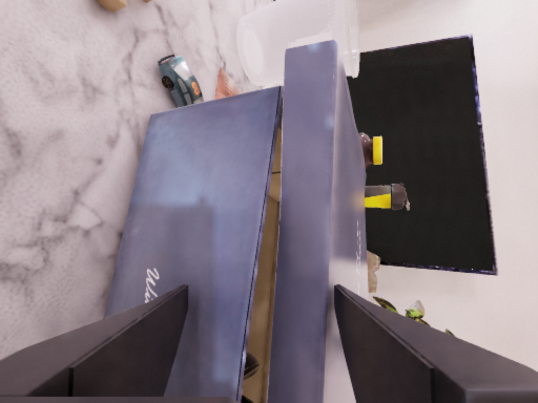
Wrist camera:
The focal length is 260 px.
Up or down, going by the wrist camera, to point the end effector at the small teal toy car at (182,75)?
The answer is up.

Is it a move to the right to line the TCP up with the point at (177,133)?
no

Gripper needs to go left or right to reach the small teal toy car at (182,75)?
Hmm, left.

distance left right from fingers to the point at (159,195) (millimeters)?
Maybe 71 millimetres left.

How far must I translate sideways so my jaws align with the point at (68,295) (millimeters)?
For the point at (68,295): 116 millimetres left.

What is the depth value of the point at (177,133) (millimeters)?
Roughly 185 millimetres.

